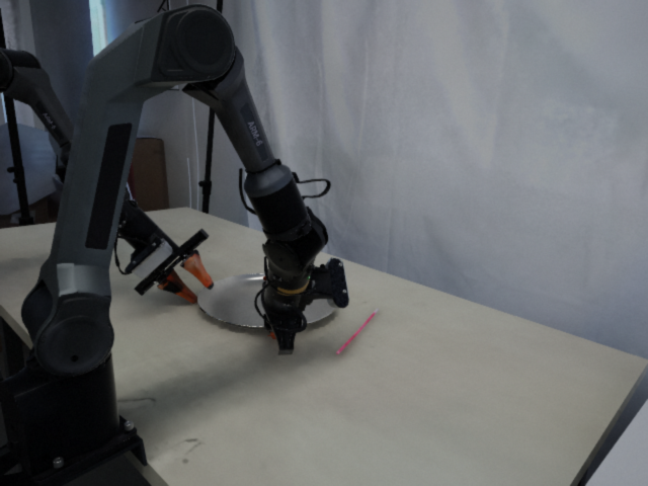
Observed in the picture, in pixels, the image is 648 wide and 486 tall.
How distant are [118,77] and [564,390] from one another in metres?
0.675

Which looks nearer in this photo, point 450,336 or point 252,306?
point 450,336

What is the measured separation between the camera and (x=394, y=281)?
42.01 inches

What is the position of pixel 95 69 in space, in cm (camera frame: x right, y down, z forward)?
(-19.1, -14.5, 40.3)

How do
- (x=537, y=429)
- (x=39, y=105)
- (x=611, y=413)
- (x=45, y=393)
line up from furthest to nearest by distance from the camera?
(x=39, y=105) → (x=611, y=413) → (x=537, y=429) → (x=45, y=393)

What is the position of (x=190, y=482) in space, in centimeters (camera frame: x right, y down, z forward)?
(-13.1, 23.6, 47.4)

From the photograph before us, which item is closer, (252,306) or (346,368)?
(346,368)

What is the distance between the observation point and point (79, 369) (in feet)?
1.379

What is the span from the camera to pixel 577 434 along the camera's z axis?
1.911 ft

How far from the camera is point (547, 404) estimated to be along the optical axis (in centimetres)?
64.1

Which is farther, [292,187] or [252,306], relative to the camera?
[252,306]

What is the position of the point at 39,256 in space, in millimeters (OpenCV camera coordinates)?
(-643, 31, 1089)

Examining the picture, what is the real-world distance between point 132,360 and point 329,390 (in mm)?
285

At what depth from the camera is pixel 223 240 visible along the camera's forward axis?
130.4cm

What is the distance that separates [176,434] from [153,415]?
1.92 inches

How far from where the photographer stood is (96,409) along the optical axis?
454 mm

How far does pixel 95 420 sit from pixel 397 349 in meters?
0.454

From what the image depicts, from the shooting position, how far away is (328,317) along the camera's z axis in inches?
34.10

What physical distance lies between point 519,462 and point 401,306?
428mm

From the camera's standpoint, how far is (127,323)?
2.611 feet

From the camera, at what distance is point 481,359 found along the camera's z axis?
2.454 feet

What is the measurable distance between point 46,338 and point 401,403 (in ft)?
1.378

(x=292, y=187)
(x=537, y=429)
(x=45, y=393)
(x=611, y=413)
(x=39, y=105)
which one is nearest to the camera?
(x=45, y=393)
